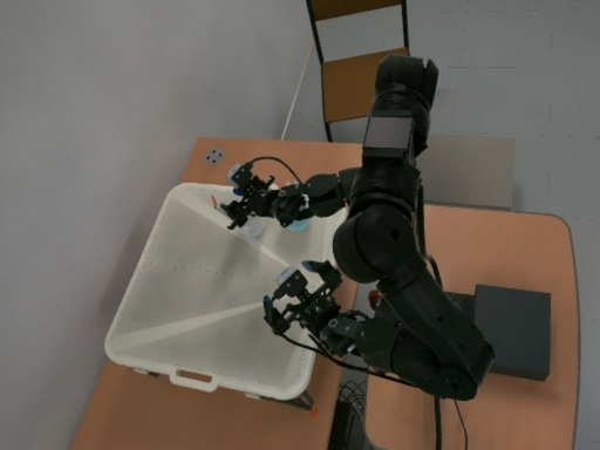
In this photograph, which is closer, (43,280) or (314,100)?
(43,280)

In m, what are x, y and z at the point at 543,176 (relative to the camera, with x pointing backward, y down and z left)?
(-2.378, -0.225, -1.124)

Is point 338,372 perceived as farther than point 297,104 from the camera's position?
No

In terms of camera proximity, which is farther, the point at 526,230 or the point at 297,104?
the point at 297,104

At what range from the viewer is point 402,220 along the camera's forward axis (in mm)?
704

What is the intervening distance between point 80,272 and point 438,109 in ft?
6.555

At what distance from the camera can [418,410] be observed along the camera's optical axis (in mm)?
1265

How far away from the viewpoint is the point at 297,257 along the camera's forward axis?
4.321 feet

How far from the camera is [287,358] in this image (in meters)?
1.186

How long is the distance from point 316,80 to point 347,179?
84.02 inches

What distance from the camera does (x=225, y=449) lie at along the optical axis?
1.334 m

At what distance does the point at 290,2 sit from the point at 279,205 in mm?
2092

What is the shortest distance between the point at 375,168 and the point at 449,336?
0.835ft

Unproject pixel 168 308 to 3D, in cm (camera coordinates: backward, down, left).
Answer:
(-132.2, 21.5, 33.9)

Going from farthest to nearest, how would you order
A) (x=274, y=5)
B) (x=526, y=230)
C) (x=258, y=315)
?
(x=274, y=5)
(x=526, y=230)
(x=258, y=315)

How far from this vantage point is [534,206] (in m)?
2.309

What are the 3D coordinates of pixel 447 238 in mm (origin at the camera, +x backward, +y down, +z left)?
(-1484, 39, -424)

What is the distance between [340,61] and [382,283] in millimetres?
1912

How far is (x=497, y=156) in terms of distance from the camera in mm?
2134

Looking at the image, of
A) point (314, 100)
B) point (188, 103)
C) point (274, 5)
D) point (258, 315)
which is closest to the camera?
point (258, 315)

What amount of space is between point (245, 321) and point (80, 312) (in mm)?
520

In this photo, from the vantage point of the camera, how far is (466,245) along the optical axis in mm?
1459

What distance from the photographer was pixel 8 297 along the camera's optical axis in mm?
1210
